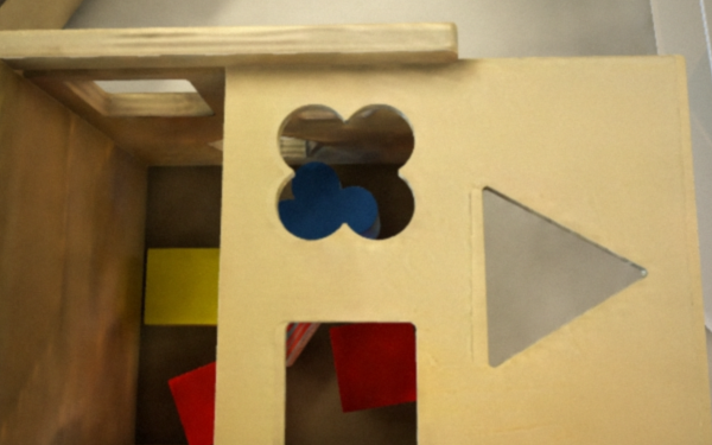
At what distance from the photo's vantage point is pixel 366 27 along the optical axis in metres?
0.207

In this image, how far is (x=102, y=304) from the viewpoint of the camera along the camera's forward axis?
28.5 centimetres

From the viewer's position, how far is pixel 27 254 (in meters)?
0.228

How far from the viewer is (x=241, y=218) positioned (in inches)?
8.30

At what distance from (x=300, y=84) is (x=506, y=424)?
0.109 metres

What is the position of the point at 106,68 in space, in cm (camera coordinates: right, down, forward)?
(-7.2, -4.5, 21.9)

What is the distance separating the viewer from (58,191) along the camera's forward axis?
9.81 inches

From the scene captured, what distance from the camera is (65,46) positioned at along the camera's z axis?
8.32 inches

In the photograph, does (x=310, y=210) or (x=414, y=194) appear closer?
(x=414, y=194)

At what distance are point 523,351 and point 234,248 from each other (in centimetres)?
8.4

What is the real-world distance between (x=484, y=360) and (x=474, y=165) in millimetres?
53

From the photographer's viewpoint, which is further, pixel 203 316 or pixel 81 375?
pixel 203 316

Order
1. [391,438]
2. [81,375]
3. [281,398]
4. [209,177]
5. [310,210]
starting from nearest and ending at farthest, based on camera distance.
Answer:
[281,398], [81,375], [310,210], [391,438], [209,177]

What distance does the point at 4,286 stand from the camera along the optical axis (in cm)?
21.4

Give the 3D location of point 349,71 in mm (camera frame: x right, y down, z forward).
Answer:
(-2, -43, 216)

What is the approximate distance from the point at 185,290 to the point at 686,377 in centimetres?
18.4

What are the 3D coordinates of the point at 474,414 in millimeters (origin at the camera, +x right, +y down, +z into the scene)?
(31, 51, 199)

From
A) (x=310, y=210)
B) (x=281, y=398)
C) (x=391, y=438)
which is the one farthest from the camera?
(x=391, y=438)

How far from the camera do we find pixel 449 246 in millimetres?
206

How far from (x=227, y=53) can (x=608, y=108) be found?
107 millimetres

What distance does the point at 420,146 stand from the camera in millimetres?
211

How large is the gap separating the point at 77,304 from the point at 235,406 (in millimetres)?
91
